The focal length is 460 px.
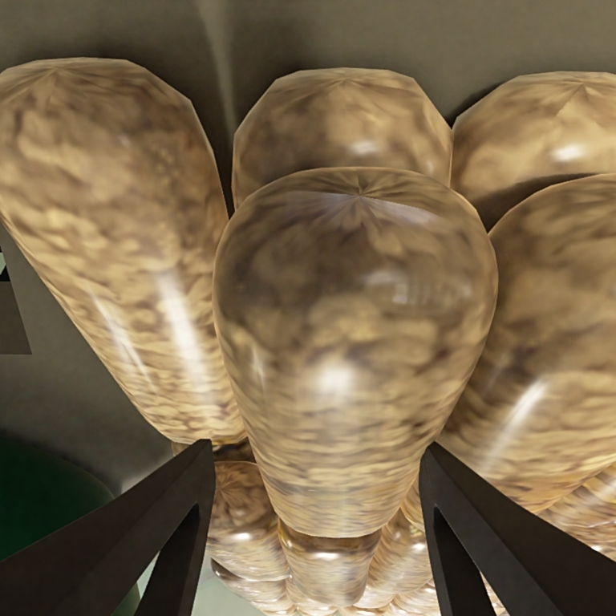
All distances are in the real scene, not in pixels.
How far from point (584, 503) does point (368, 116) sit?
5.16 inches

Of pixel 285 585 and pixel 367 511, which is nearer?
pixel 367 511

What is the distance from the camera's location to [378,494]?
12.3cm

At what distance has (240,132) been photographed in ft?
0.295

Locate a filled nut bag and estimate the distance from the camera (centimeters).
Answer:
[355,265], 6.0 centimeters

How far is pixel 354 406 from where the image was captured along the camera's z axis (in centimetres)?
7.8

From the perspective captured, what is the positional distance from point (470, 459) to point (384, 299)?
6.2 centimetres

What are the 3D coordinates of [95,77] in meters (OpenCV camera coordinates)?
(-0.038, -0.041, 0.082)

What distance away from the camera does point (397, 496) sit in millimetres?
133

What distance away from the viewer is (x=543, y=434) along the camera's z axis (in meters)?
0.085

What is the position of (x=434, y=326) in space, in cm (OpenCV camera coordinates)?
(1.8, 0.3, 6.4)

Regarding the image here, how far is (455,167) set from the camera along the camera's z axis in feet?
0.303

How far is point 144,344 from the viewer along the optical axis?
124 mm

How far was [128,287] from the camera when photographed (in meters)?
0.105

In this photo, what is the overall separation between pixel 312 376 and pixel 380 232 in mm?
25

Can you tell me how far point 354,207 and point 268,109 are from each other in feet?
0.108

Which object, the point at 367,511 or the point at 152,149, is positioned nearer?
the point at 152,149
